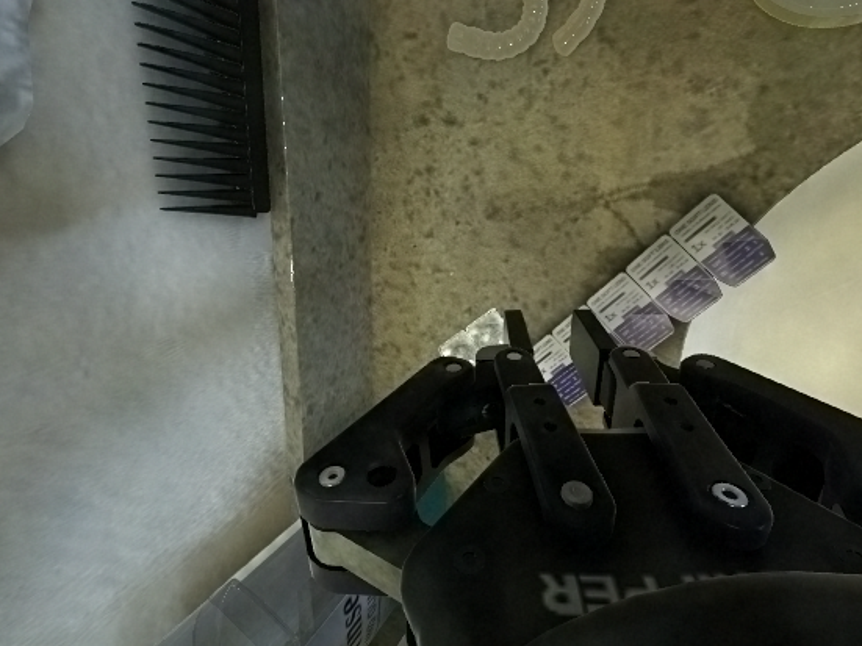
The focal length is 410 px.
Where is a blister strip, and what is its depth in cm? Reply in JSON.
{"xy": [623, 308], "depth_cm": 23.9}
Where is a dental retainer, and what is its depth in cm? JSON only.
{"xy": [534, 5], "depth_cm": 22.5}
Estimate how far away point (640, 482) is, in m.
0.081
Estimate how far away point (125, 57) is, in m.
0.187
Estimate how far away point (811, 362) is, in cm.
32.0
